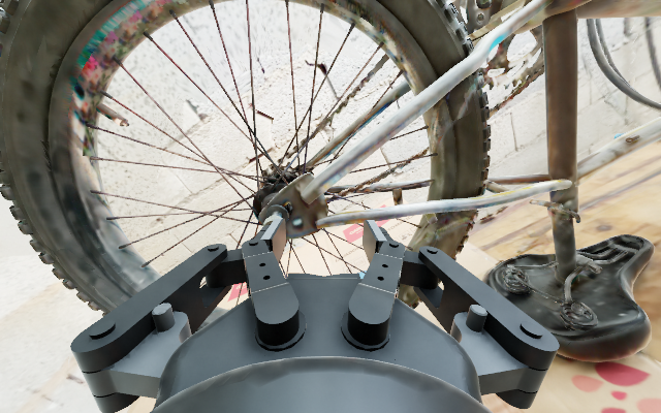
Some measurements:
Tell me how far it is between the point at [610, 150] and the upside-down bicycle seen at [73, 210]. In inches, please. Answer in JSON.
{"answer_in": 25.7}

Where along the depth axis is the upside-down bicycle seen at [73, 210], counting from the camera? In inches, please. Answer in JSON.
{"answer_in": 8.0}

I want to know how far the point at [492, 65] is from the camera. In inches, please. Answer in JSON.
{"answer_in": 10.8}

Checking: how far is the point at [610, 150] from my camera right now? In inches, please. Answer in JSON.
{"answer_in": 11.2}

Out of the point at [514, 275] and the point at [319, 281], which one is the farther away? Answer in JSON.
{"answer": "point at [514, 275]"}

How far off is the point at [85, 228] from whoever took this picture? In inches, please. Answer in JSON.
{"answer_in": 8.3}

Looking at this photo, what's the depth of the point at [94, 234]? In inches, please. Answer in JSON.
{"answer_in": 8.5}

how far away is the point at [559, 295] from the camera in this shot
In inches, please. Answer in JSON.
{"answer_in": 14.5}

